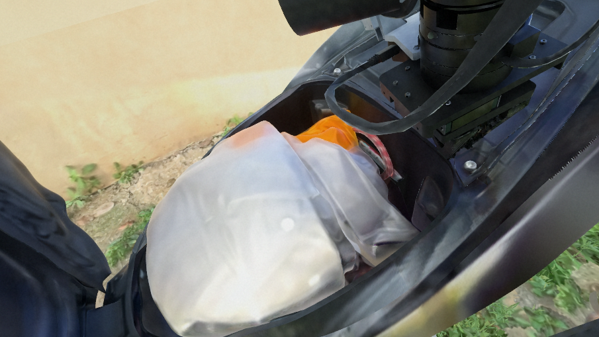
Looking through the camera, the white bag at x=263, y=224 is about 27 cm away.
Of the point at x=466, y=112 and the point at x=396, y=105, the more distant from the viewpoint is the point at x=396, y=105.
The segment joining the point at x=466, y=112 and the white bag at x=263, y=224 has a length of 20 cm.
